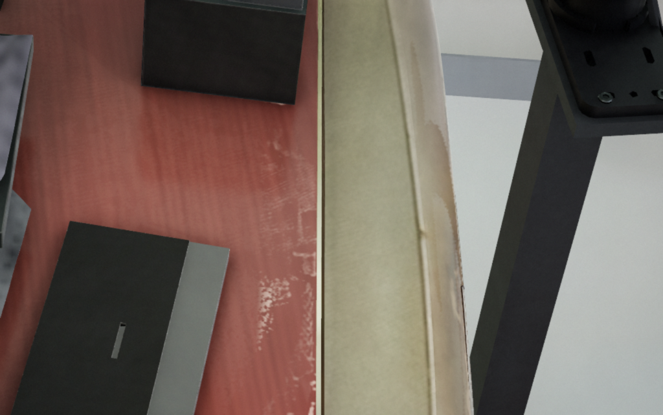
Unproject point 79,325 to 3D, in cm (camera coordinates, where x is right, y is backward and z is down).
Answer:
(-14.2, -110.5, 6.7)

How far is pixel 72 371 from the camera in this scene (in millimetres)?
1081

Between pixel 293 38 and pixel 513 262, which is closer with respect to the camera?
pixel 293 38

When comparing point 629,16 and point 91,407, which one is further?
point 629,16

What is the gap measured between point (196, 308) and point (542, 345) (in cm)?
50.8

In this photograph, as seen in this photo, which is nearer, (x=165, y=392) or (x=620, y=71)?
(x=165, y=392)

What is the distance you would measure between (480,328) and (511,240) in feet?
0.43

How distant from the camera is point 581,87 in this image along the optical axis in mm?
1259

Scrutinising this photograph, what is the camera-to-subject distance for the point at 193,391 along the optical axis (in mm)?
1083

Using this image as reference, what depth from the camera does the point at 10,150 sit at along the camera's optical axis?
1.14 meters

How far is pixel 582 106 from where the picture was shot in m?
1.25

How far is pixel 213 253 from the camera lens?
3.789ft

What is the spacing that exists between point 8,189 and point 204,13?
181mm

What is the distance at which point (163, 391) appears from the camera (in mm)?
1080

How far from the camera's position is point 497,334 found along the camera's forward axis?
1544 millimetres

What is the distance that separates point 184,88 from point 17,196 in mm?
157

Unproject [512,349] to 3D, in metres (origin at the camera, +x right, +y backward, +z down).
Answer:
(0.144, -1.563, 0.113)
